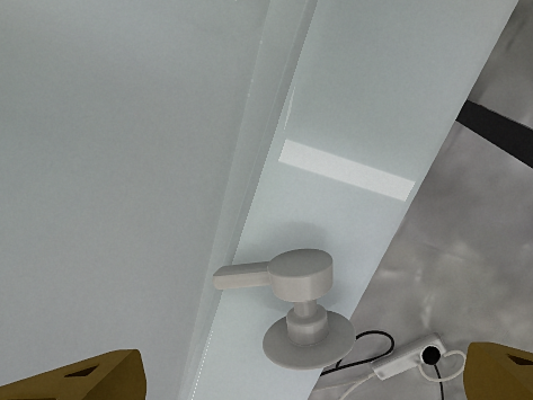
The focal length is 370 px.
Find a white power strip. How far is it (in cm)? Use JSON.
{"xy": [422, 347], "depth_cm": 97.7}
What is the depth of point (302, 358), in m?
0.151
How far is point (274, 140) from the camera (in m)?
0.147
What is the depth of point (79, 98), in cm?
37.9
